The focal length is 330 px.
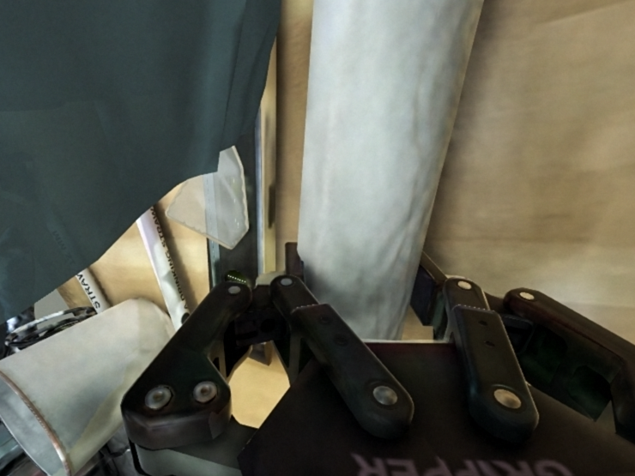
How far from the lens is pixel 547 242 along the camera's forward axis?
0.15 meters

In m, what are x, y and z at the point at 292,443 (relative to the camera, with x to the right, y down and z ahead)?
(-0.006, 0.041, 0.065)

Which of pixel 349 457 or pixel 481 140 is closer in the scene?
pixel 349 457

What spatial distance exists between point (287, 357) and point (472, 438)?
6.1cm

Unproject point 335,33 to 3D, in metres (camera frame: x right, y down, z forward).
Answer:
(0.004, -0.061, 0.104)

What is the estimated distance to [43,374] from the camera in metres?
0.19

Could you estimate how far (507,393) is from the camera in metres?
0.07

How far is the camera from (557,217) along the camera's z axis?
0.14m

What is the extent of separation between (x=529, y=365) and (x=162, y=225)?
0.23 meters

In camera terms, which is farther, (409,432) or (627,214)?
(627,214)

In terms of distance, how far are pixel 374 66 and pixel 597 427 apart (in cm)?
10.3

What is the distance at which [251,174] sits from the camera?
0.17 metres

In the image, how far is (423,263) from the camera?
14.8 centimetres

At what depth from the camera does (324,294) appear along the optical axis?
13.6 cm

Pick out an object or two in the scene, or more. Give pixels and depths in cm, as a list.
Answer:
- wrapped straw (178,298): 23.5 cm
- whitish container (81,371): 20.0 cm

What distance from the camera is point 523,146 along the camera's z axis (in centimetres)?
14.1

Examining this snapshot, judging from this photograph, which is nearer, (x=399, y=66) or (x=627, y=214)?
(x=399, y=66)

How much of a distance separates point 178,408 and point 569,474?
0.08 metres
